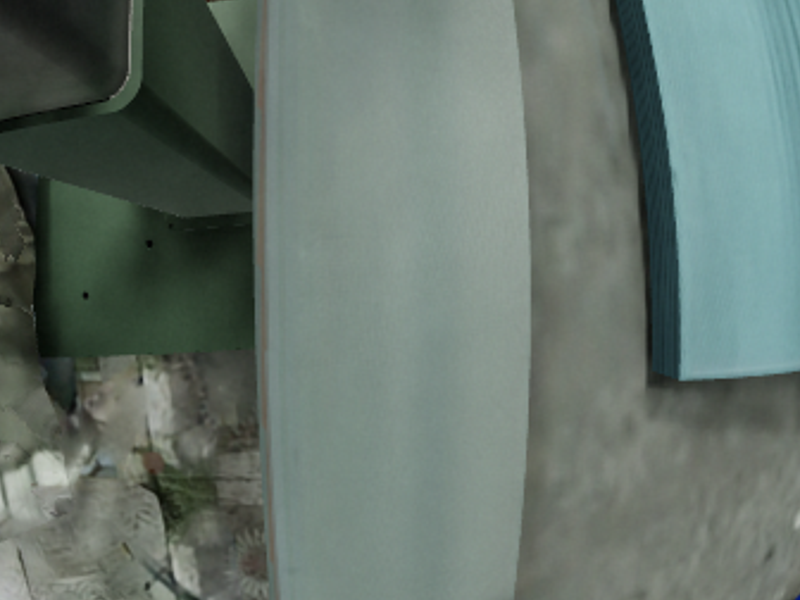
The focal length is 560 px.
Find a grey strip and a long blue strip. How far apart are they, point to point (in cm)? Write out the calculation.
Grey strip: pixel (425, 451), depth ≈ 12.7 cm
Long blue strip: pixel (729, 179), depth ≈ 11.8 cm
Offset in the image plane ≈ 10.3 cm
Depth offset = 12.7 − 11.8 = 0.9 cm
Straight-line distance = √(offset in the image plane² + depth offset²) = √(10.3² + 0.9²) = 10.3 cm
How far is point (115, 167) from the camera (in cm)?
38.8
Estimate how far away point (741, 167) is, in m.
0.117
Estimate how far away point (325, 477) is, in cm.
12.6
